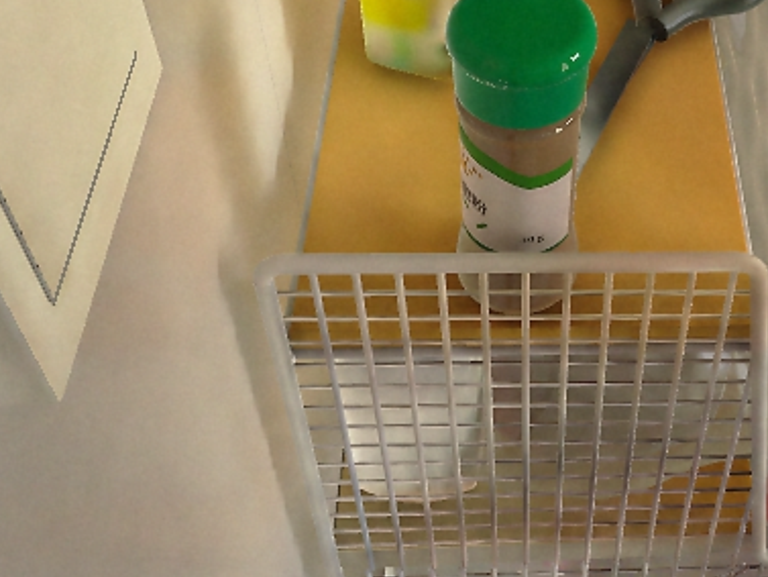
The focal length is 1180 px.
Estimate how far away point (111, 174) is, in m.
0.223
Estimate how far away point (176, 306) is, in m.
0.306
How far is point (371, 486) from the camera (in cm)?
46.6
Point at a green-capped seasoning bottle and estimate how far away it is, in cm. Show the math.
Location: (530, 64)
Endpoints: (448, 49), (594, 49)
Apparent size = 594 - 448 = 146 px
Real size ≈ 3.9 cm
Distance from the camera = focal length · real size / apparent size = 1180 · 3.9 / 146 = 31.5 cm
